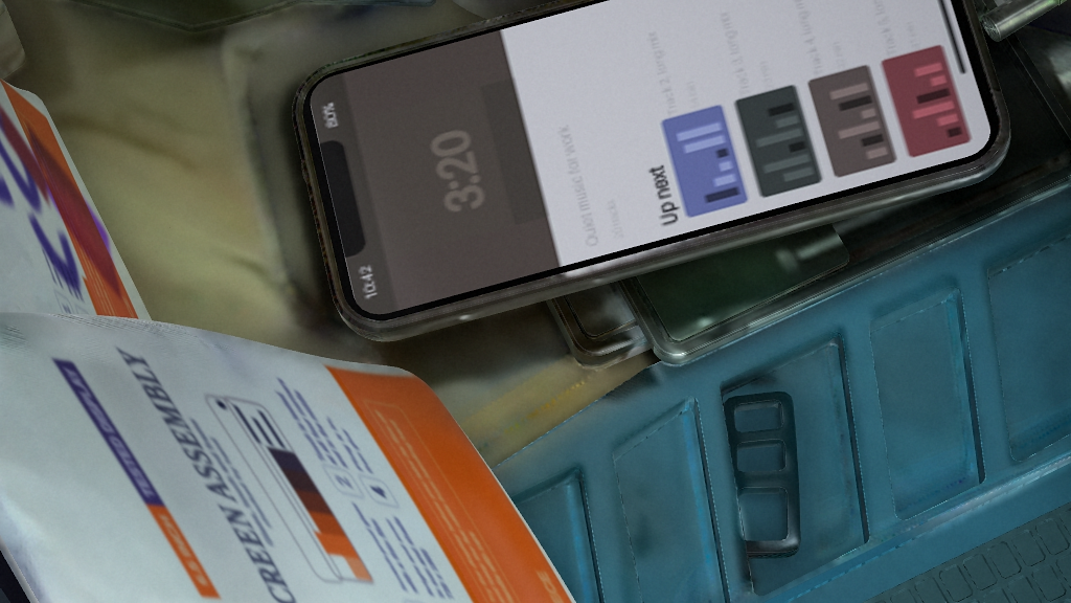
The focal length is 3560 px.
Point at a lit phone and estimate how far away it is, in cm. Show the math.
Pixel: (779, 131)
Edges: (313, 214), (983, 33)
Span in pixels = √((983 − 313)² + (214 − 33)²) = 694 px
Physical span ≈ 14.0 cm
Distance = focal length × physical span ÷ span in pixels = 3560 × 14.0 ÷ 694 = 71.8 cm
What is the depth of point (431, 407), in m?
0.68
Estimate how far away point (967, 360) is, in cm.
71.1
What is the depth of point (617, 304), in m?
0.72
